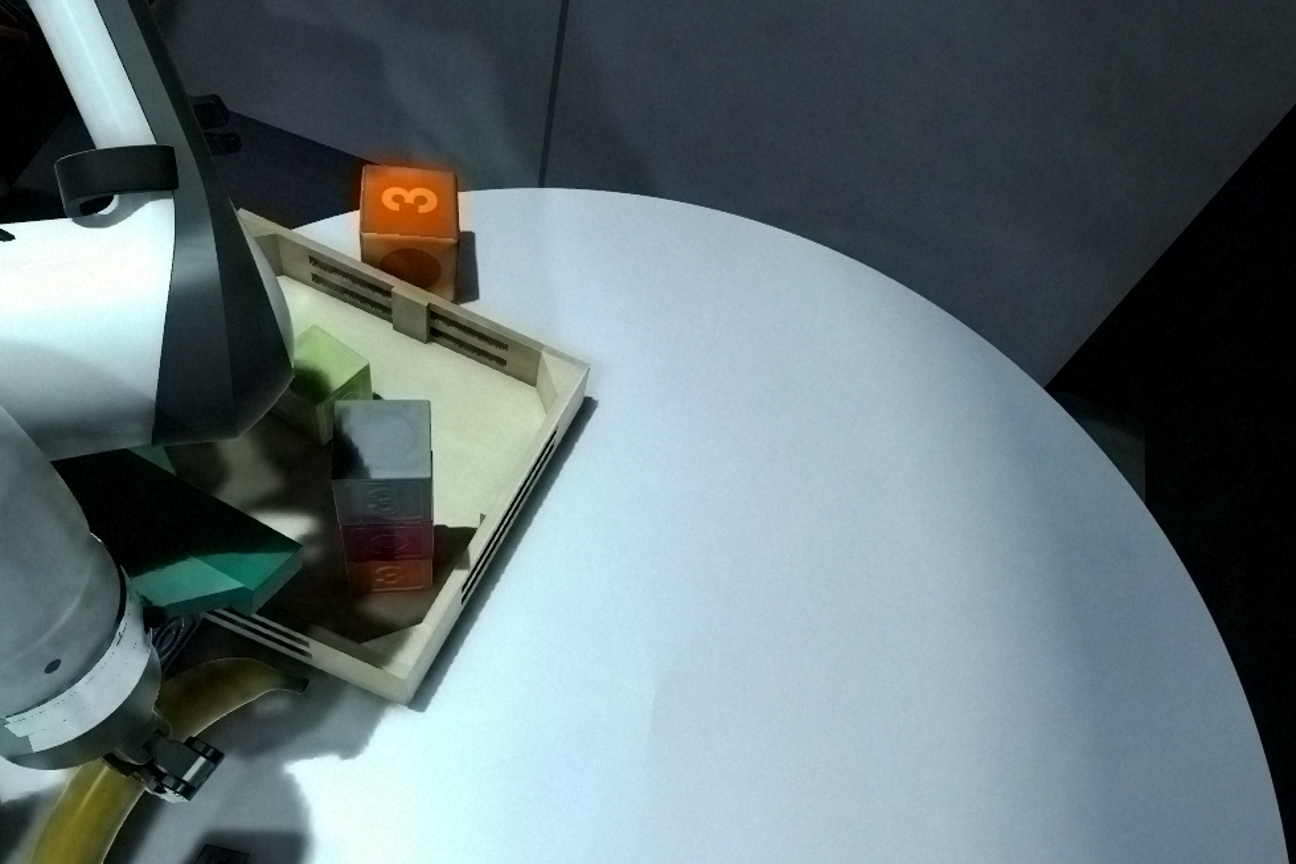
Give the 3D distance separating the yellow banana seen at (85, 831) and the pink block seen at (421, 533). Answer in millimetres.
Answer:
230 mm.
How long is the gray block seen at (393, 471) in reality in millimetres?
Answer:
75 mm.
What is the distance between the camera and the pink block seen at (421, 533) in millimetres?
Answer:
609 mm.
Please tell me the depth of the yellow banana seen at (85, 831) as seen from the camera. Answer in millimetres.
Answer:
519 mm.
